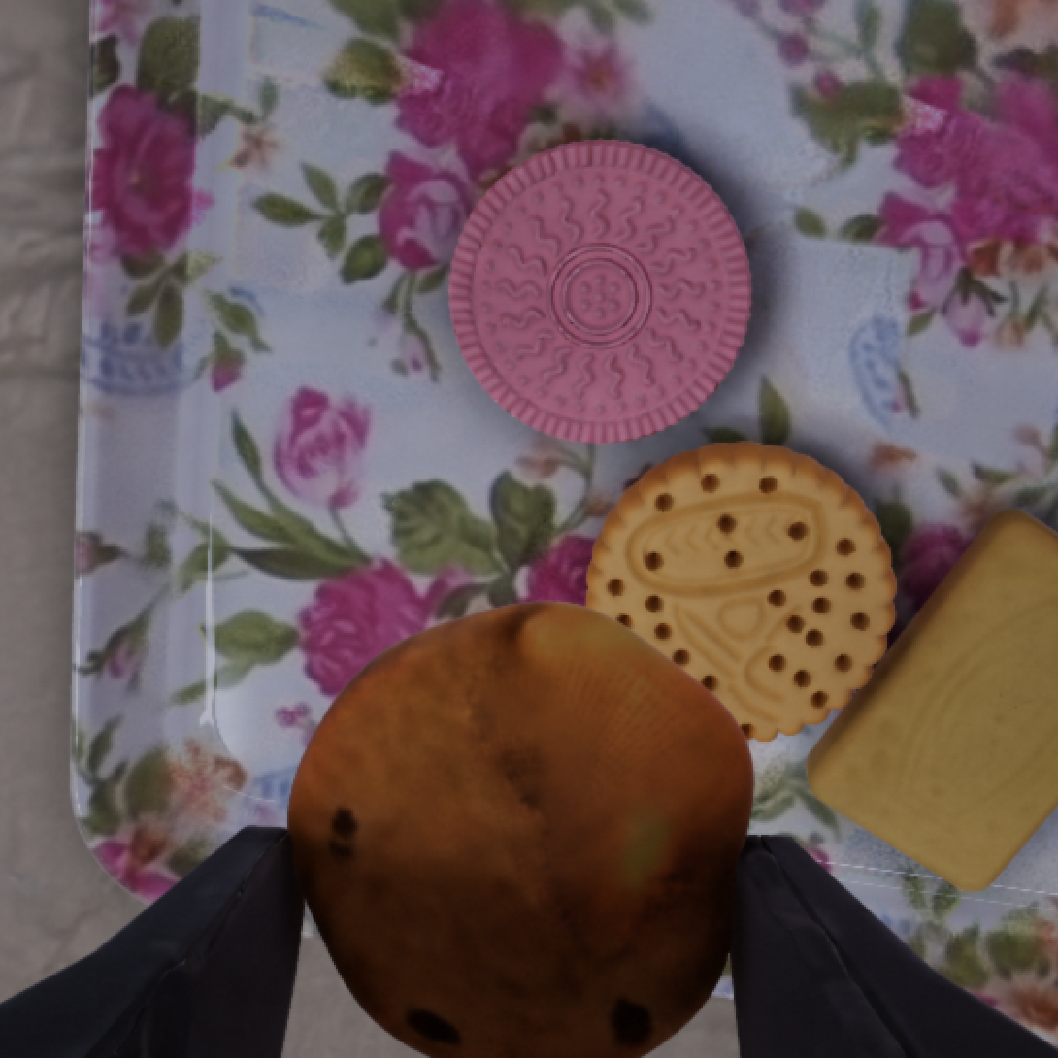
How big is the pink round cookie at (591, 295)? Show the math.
Physical size ≈ 4.5 cm
Edges: (461, 351), (739, 232)
Size in pixels = √((739 − 461)² + (351 − 232)²) = 302 px
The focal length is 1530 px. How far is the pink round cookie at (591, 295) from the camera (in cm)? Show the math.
Depth = focal length × physical size ÷ size in pixels = 1530 × 4.5 ÷ 302 = 22.8 cm
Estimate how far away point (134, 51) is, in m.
0.224
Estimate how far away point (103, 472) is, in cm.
23.9
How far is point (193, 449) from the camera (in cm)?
24.8
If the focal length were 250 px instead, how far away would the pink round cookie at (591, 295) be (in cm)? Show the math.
Depth = focal length × physical size ÷ size in pixels = 250 × 4.5 ÷ 302 = 3.7 cm
